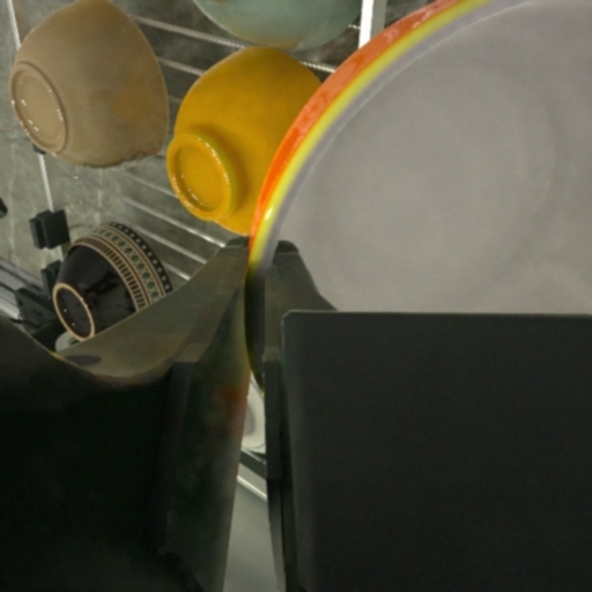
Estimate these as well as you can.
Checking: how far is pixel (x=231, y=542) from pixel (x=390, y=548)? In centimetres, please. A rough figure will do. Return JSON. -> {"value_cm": 82}
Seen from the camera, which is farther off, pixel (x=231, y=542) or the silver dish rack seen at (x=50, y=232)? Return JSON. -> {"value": "pixel (x=231, y=542)"}
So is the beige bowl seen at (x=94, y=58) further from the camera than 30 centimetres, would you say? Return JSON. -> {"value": true}
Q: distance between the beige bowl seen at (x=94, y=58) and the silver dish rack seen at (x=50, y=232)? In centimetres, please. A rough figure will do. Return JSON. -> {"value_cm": 19}
